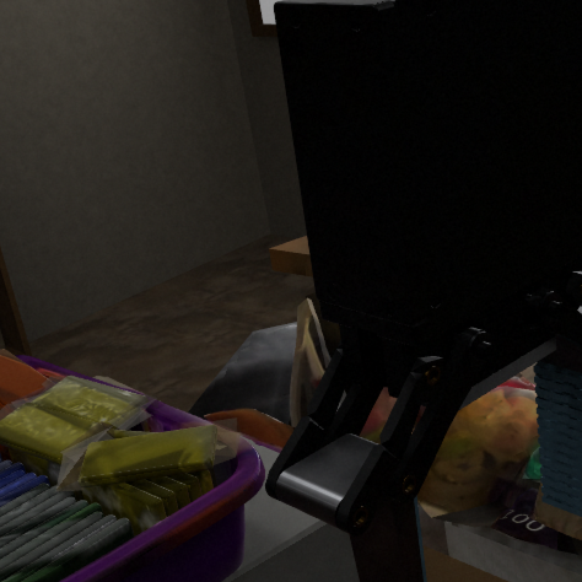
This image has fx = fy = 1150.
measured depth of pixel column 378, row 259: 316 millimetres
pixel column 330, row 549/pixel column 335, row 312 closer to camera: Pixel column 335, row 312
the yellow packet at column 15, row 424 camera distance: 655 millimetres
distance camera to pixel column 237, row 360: 2106 millimetres
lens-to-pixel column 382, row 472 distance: 322 millimetres
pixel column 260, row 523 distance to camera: 654 millimetres
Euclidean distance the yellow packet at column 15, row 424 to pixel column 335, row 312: 364 millimetres
